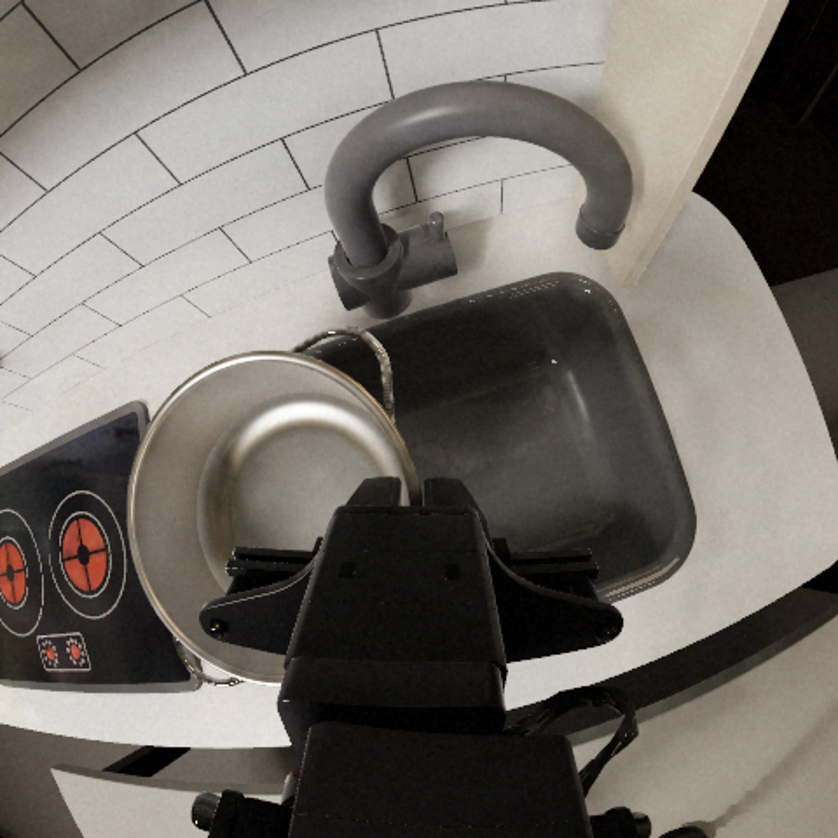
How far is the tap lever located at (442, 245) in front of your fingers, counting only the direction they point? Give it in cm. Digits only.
9.7
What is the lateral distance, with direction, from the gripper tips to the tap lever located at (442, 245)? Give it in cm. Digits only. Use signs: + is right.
1.2
